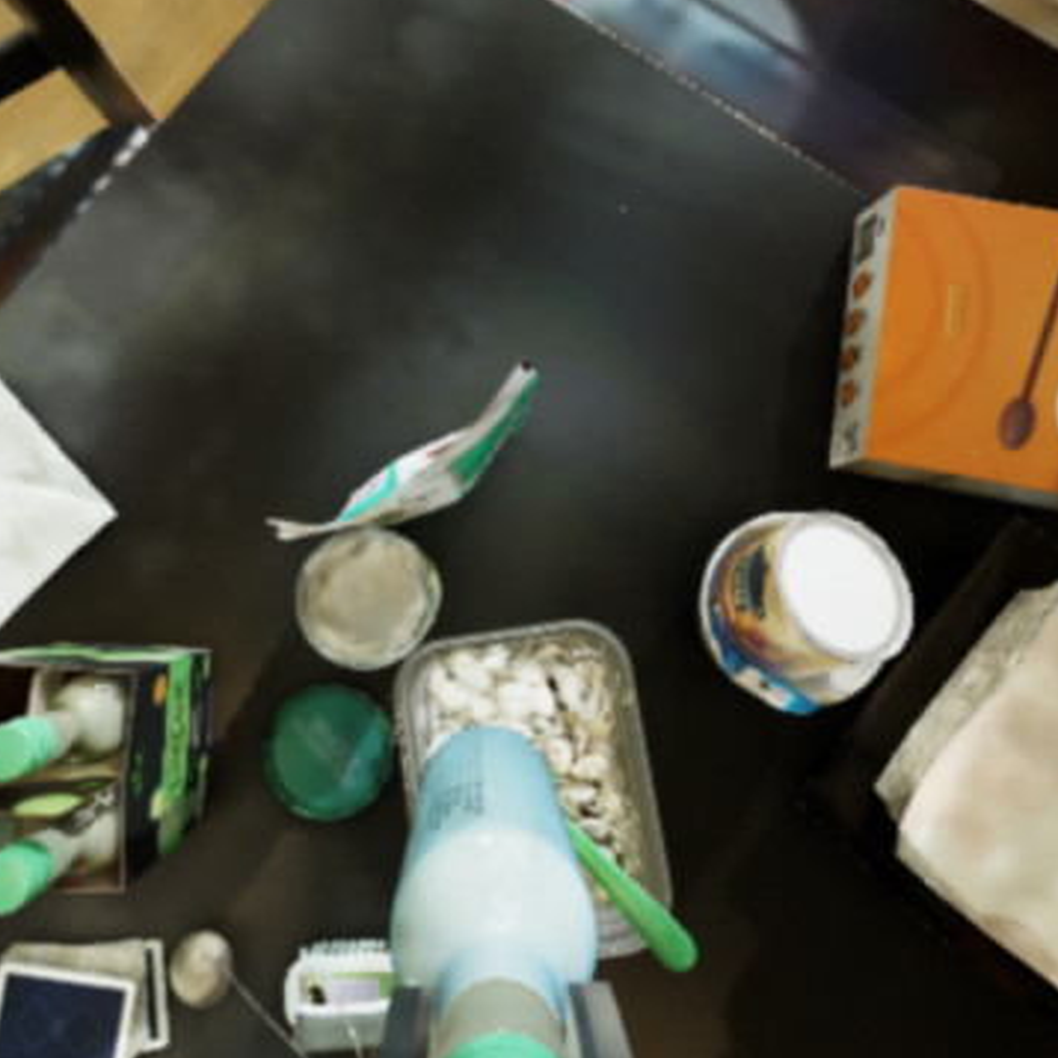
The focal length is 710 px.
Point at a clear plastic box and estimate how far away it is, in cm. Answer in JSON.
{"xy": [650, 852], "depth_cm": 40.8}
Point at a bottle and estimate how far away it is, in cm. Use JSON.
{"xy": [514, 943], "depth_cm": 13.9}
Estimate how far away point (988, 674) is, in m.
0.418
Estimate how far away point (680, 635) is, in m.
0.486
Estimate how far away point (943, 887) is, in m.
0.386
